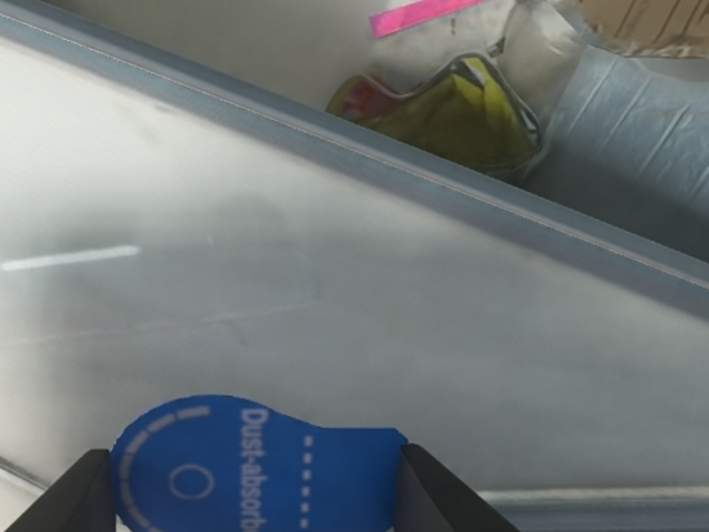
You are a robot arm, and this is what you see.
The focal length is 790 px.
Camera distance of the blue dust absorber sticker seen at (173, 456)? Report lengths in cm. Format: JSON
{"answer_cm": 10.9}

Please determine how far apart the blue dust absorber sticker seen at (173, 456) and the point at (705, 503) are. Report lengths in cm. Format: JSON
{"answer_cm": 11.8}

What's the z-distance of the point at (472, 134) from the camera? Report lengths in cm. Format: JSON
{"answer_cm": 91.8}

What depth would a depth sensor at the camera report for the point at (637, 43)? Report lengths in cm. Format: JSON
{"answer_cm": 62.1}

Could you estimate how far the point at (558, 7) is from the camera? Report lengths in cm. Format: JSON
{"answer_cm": 73.6}

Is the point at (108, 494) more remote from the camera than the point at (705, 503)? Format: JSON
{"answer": false}

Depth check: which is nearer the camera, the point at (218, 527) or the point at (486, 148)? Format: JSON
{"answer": "point at (218, 527)"}

